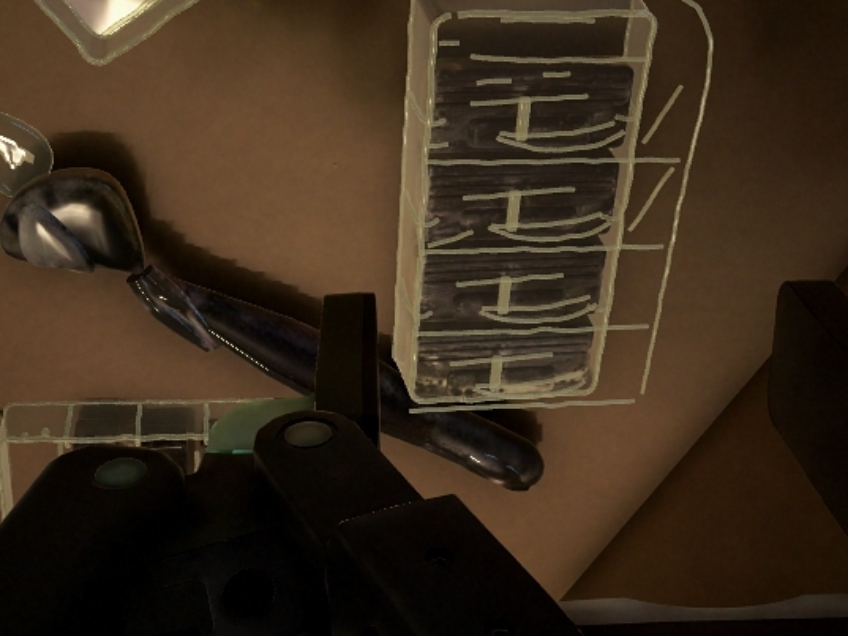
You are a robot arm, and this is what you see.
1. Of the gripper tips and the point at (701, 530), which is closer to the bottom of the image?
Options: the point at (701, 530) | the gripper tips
the point at (701, 530)
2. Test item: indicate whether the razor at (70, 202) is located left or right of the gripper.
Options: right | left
left
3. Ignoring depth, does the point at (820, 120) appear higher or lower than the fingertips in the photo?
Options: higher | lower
higher
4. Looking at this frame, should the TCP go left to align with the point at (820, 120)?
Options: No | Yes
No
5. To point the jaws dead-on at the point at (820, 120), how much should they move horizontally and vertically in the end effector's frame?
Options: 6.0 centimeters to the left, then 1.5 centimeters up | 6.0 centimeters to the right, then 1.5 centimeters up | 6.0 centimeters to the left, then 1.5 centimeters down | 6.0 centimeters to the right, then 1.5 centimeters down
6.0 centimeters to the right, then 1.5 centimeters up
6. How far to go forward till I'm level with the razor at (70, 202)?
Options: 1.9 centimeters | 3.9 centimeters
3.9 centimeters
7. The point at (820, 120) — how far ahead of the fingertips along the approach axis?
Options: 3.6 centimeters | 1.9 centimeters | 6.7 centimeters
6.7 centimeters
